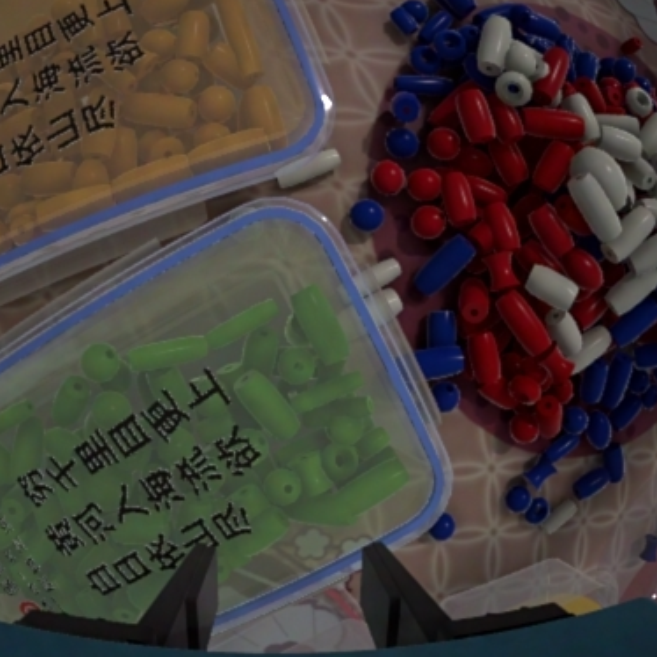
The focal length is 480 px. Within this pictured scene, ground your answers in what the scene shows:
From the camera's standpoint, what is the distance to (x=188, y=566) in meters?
0.12

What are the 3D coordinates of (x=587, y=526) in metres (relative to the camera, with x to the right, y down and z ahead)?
(0.175, 0.126, 0.265)

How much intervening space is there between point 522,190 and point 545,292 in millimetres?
72

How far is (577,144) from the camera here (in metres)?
0.20

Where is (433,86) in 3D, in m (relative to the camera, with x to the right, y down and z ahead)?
(0.056, -0.125, 0.222)

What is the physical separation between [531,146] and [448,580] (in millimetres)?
244

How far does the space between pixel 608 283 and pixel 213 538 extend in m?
0.22

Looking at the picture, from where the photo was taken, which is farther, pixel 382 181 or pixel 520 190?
pixel 520 190

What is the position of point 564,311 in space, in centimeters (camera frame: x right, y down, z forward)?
(11.6, -0.9, 21.4)

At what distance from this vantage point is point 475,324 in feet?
0.75

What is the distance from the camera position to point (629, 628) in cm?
5.7

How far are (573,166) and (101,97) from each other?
0.670ft

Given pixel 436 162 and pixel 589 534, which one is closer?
pixel 436 162

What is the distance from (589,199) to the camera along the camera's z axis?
18.6cm

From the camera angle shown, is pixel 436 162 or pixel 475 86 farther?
pixel 436 162

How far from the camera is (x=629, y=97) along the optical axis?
211 mm

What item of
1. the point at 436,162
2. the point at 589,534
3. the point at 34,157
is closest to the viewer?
the point at 34,157

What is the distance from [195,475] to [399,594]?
0.295 ft

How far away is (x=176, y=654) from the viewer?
0.183 ft

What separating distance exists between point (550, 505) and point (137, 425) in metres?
0.24

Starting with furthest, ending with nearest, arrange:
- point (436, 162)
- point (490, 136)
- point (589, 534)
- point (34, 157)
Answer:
1. point (589, 534)
2. point (436, 162)
3. point (490, 136)
4. point (34, 157)

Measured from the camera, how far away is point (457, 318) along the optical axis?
231 millimetres

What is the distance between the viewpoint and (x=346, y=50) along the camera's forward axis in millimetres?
224
